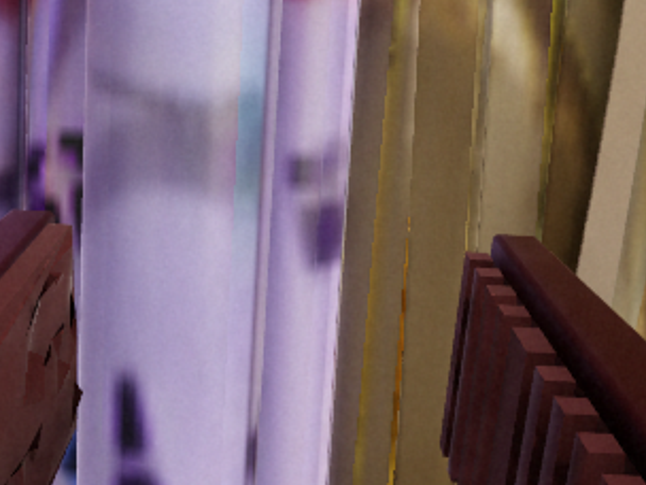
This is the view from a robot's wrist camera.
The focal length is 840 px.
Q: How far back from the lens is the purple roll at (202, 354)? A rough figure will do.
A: ~5 in.
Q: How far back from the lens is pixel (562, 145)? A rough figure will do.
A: ~6 in.
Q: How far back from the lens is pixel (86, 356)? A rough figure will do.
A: ~5 in.
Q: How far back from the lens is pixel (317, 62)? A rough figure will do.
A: ~5 in.
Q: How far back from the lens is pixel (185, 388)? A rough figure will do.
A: ~5 in.
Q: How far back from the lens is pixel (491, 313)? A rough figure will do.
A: ~3 in.
